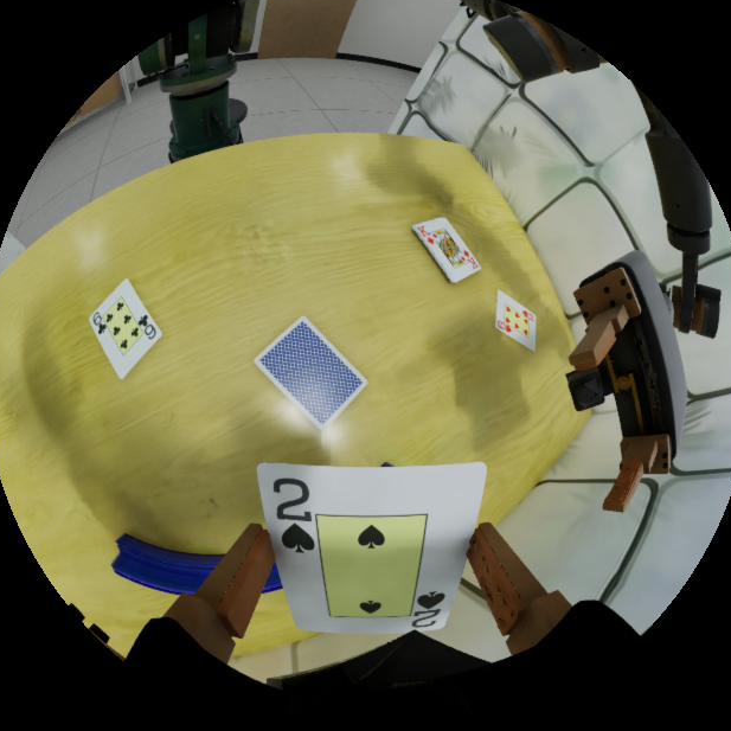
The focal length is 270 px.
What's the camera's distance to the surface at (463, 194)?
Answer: It's roughly 0.349 metres from the lens.
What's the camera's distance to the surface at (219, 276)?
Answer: It's roughly 0.218 metres from the lens.
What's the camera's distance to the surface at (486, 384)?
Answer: It's roughly 0.289 metres from the lens.
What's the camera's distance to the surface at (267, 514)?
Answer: It's roughly 0.064 metres from the lens.
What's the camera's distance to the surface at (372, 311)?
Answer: It's roughly 0.260 metres from the lens.
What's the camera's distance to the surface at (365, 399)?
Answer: It's roughly 0.242 metres from the lens.
